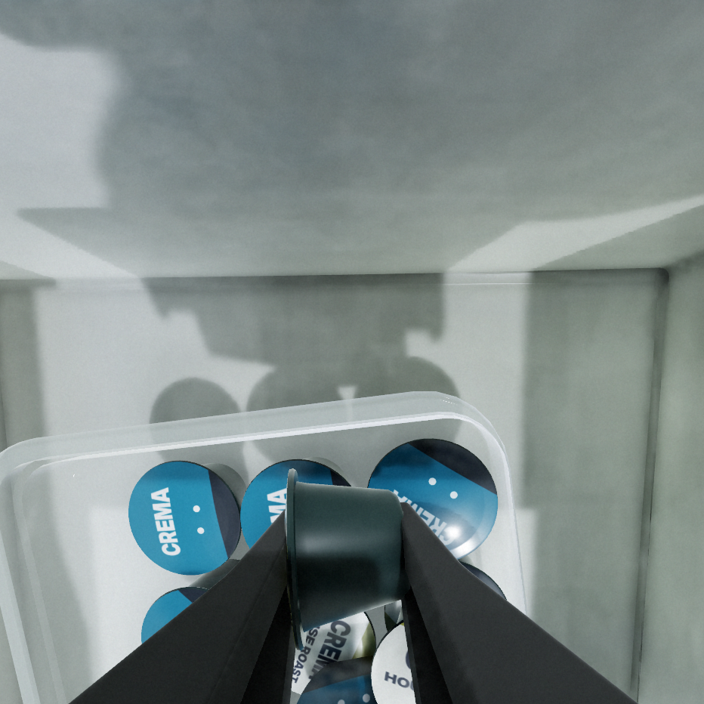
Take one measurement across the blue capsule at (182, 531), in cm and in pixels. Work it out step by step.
Actual size ≈ 3.9 cm
Edges: (177, 574), (192, 462)
Size in pixels = √((192 - 177)² + (574 - 462)²) = 113 px
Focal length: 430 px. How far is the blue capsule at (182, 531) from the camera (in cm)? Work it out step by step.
Distance = focal length · actual size / size in pixels = 430 · 3.9 / 113 = 14.8 cm
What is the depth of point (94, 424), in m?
0.174
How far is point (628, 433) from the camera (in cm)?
14.6
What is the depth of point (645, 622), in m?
0.149
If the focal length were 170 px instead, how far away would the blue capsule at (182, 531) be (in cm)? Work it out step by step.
Distance = focal length · actual size / size in pixels = 170 · 3.9 / 113 = 5.9 cm
